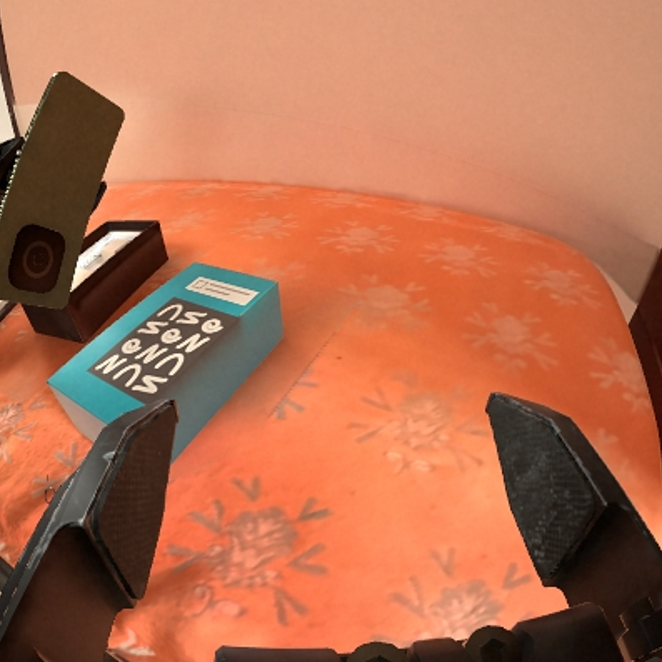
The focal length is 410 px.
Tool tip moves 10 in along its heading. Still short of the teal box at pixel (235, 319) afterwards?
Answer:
No
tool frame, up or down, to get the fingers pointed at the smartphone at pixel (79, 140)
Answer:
Go up.
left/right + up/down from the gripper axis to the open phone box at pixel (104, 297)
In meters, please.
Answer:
Move the gripper 0.228 m left and 0.087 m down.
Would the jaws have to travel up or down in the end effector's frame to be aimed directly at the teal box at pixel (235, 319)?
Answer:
Shift down.
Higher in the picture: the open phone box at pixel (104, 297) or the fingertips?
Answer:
In the picture, the open phone box at pixel (104, 297) appears higher than the fingertips.
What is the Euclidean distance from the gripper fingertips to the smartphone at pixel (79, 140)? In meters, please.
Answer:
Looks like 0.262 m.
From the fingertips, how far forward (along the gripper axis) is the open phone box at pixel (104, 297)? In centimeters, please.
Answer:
Estimated 31.7 cm.
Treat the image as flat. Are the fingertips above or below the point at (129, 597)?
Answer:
In the image, the fingertips are above the point at (129, 597).
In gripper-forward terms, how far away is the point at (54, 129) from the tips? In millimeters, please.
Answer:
Around 171 mm forward.
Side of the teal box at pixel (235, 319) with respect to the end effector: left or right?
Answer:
Left, as far as I can tell.
